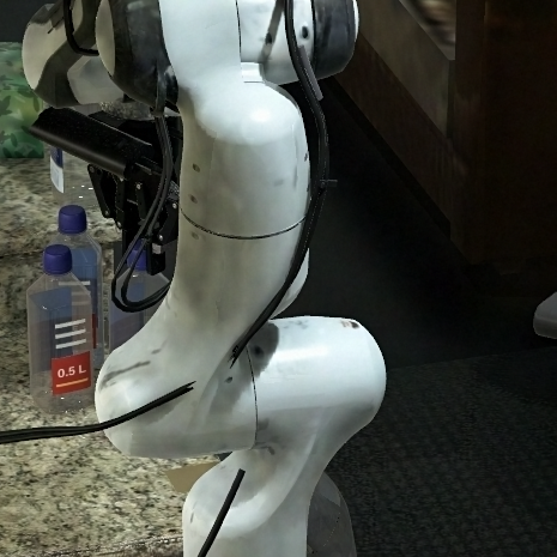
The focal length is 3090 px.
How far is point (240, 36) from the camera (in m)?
2.53
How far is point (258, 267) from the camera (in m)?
2.56
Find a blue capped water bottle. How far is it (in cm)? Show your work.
Pixel: (56, 347)
Edges: (28, 342), (92, 339)
Apparent size = sqrt((92 - 28)^2 + (342 - 339)^2) = 64 px
Actual size ≈ 6.8 cm
Distance from the camera = focal length * actual size / apparent size = 3090 * 6.8 / 64 = 328.3 cm
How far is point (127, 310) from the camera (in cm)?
297.4
